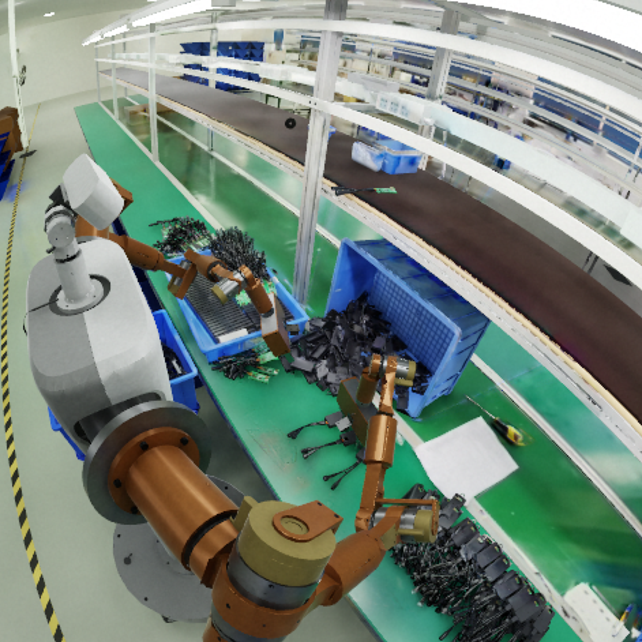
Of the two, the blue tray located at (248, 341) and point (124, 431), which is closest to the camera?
point (124, 431)

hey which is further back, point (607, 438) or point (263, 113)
point (263, 113)

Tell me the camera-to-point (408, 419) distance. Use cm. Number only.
112.4

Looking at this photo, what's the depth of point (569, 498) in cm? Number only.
94.5

